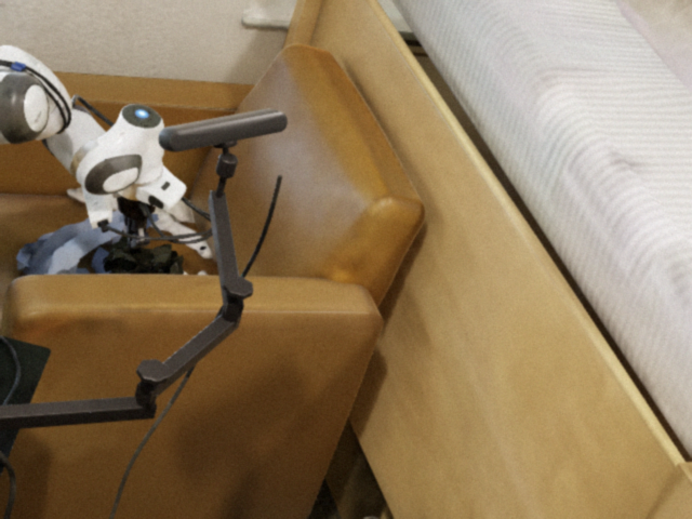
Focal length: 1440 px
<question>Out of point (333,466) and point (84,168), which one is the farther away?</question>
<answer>point (333,466)</answer>
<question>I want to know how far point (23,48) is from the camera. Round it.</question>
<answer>approximately 315 centimeters</answer>
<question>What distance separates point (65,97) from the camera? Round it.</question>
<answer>approximately 230 centimeters</answer>
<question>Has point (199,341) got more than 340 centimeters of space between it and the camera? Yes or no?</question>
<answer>no</answer>
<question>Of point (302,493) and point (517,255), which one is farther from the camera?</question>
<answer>point (302,493)</answer>
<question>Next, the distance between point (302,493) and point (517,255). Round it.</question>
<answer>approximately 78 centimeters</answer>
